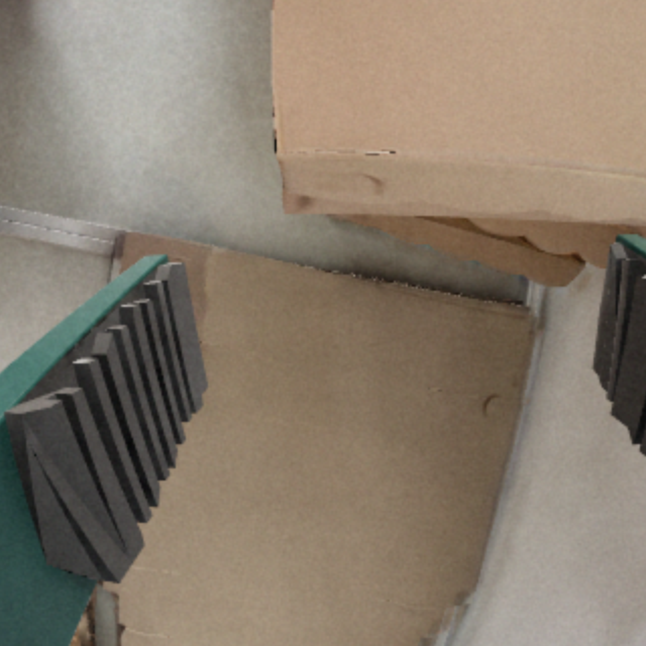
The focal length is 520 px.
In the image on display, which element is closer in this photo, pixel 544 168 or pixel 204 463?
pixel 544 168

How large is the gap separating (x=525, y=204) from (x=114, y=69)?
39.2 centimetres

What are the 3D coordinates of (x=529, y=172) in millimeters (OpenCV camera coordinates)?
(52, -38, 120)

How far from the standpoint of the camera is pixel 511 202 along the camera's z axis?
0.141 meters

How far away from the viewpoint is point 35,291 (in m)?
0.386

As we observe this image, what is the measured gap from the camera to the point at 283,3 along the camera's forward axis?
10.9 centimetres

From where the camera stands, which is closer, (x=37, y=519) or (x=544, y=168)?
(x=37, y=519)

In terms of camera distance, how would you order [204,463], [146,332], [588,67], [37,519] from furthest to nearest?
1. [204,463]
2. [588,67]
3. [146,332]
4. [37,519]

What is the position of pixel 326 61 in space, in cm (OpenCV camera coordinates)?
(0.0, -6.1, 11.1)

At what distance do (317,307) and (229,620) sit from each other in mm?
289

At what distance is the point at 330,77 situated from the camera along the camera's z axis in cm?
11.1

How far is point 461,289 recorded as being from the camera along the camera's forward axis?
42.6 cm

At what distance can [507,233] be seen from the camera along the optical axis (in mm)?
296

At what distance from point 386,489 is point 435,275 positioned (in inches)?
7.20

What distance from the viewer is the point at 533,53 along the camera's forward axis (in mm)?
115

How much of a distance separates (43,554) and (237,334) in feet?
1.135

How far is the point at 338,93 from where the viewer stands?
11.1cm

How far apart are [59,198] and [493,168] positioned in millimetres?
382

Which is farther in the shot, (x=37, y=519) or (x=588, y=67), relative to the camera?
(x=588, y=67)

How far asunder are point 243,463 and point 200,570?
0.108 meters

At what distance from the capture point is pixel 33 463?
4.1 cm

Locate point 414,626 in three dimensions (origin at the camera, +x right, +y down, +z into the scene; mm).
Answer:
(79, 285, 419)

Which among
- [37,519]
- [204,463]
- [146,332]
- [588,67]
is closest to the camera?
[37,519]
